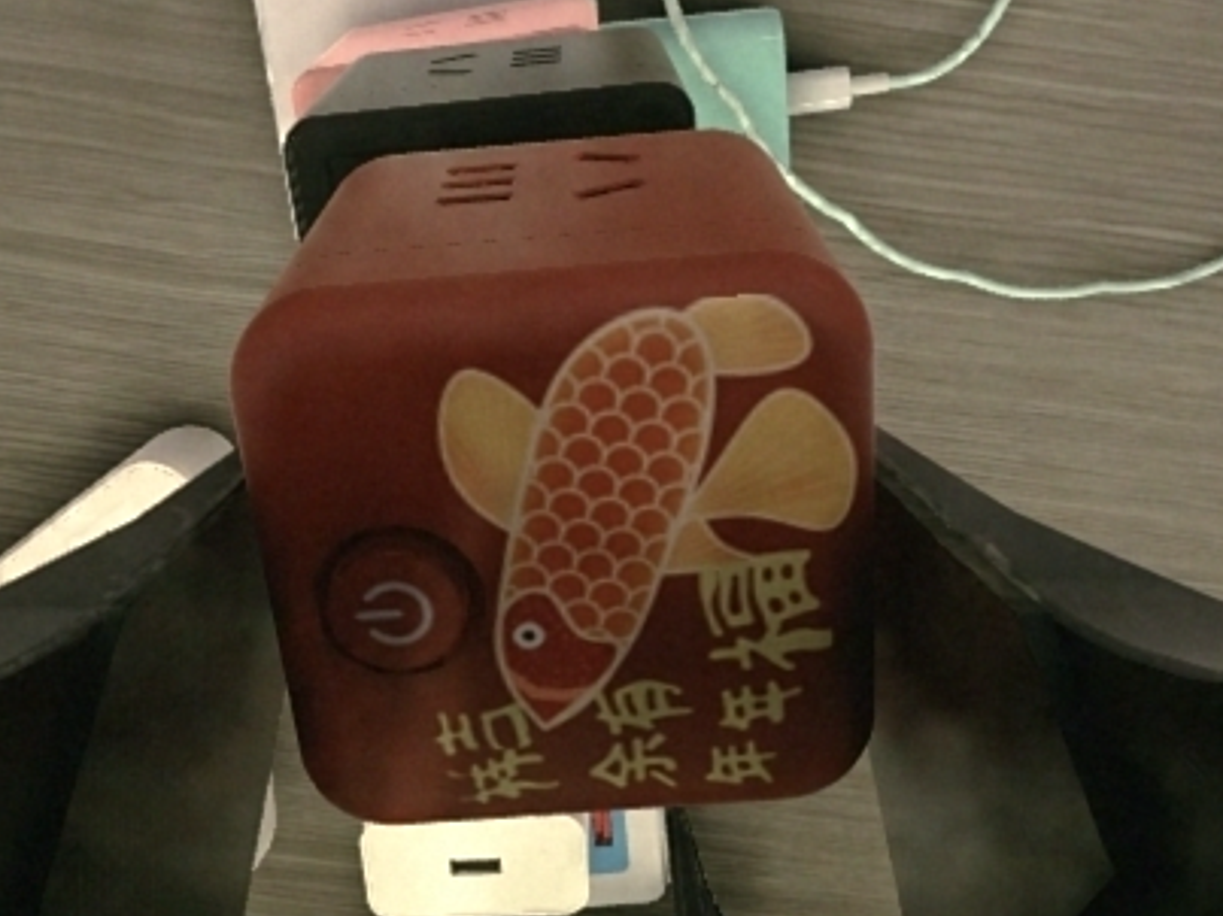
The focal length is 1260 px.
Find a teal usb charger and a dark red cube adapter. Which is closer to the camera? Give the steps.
Teal usb charger: at (754, 31), depth ≈ 29.3 cm
Dark red cube adapter: at (644, 489), depth ≈ 11.0 cm
Depths: 11.0 < 29.3
Closer to the camera: dark red cube adapter
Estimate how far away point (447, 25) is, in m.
0.262
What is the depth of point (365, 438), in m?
0.108
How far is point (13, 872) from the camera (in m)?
0.078
